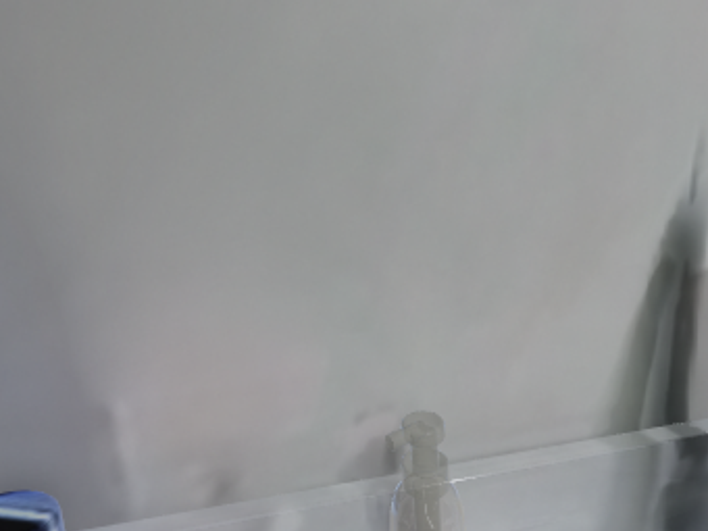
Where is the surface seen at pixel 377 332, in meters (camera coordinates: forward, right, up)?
(0.490, 0.016, -0.046)

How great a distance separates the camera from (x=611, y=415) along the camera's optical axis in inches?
21.68

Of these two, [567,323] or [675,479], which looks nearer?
[567,323]

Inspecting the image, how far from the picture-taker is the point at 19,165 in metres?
0.41

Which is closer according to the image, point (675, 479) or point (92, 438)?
point (92, 438)

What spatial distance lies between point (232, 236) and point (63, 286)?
0.11 metres

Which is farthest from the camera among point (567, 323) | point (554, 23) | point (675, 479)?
point (675, 479)

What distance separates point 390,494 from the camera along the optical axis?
501 millimetres

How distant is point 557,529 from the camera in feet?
1.78

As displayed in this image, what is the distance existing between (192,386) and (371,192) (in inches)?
6.79

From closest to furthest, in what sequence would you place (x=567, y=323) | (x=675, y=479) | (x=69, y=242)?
(x=69, y=242) → (x=567, y=323) → (x=675, y=479)

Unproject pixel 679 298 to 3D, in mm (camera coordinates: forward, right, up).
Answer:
(536, 243, -25)

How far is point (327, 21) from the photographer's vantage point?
43.1cm

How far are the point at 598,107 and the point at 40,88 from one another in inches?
13.57

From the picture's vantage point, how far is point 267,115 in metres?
0.44

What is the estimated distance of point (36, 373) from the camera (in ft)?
1.47

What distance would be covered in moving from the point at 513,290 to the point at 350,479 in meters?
0.18

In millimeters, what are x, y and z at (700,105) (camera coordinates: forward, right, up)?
(497, 237, 109)

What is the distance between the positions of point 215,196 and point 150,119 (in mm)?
58

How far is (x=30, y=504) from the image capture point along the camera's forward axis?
1.367 ft

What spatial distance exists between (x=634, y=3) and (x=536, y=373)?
0.845 ft

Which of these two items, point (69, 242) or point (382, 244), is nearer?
point (69, 242)

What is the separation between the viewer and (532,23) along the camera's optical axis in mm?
457
